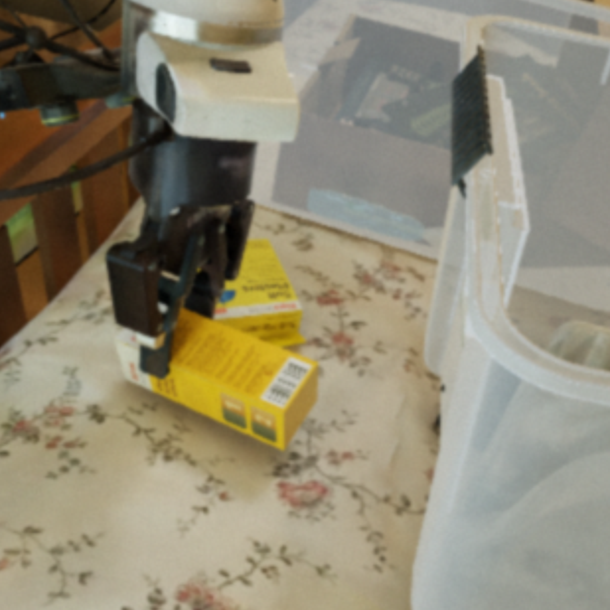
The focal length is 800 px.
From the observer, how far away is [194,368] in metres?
0.537

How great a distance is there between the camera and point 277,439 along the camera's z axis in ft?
1.750

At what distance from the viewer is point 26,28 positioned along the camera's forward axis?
0.470 meters

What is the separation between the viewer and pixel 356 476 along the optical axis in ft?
1.800

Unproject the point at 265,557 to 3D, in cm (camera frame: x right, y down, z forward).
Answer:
(-2.5, 15.7, 47.9)

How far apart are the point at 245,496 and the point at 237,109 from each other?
249 millimetres

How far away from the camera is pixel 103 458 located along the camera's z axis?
527 mm

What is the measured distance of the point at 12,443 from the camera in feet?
1.765

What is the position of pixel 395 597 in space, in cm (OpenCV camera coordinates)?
(5.7, 18.5, 48.2)

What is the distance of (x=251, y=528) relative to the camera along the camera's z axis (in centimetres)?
49.9

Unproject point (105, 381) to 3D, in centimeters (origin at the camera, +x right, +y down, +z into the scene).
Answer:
(-14.7, 5.9, 59.4)

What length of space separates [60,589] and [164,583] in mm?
57

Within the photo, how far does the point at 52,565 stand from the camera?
44.9cm

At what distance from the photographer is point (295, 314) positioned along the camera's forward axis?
25.86 inches
